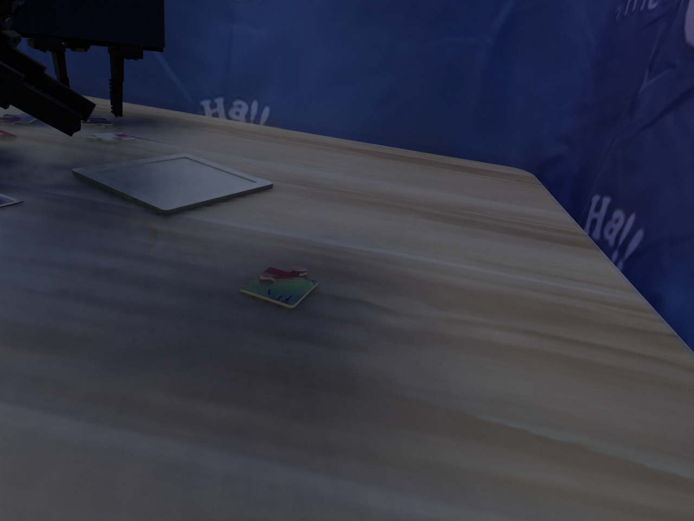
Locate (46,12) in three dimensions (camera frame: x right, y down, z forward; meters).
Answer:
(-0.281, -0.232, 0.433)

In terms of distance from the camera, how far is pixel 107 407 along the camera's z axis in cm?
15.6

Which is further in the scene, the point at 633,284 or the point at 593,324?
the point at 633,284

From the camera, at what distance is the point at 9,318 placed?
192mm

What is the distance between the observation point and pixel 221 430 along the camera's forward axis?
0.15m

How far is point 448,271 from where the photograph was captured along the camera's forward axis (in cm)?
29.1

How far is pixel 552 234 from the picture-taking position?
38.4cm

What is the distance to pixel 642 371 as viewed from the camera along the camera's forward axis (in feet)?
0.72

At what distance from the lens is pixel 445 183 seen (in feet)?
1.60

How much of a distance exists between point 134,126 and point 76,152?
130mm

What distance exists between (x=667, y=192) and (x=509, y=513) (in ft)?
0.96

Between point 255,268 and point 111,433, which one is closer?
point 111,433

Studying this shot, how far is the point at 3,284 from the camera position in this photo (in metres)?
0.21

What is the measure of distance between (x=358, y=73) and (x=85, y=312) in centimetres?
47.8

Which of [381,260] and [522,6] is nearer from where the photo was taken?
[381,260]

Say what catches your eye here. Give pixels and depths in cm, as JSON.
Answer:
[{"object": "white puzzle board", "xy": [136, 184], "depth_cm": 34.8}]

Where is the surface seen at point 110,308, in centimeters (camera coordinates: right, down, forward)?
(-10.6, 2.1, 20.7)

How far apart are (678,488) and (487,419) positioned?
0.07 metres
